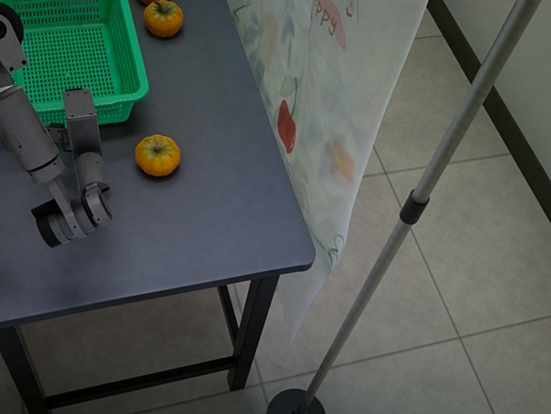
[request] How far does the camera sit from the orange pumpkin near column 158, row 150? Roughly is fine.
[reply] roughly 1.2 meters
[request] What's the camera's distance to the green plastic basket near column 126, row 56? Roughly is fine.
[reply] roughly 1.3 meters
[request] Looking at this photo, what's the depth of the spot at column 81, row 387? Roughly is fine.
[reply] roughly 1.8 meters
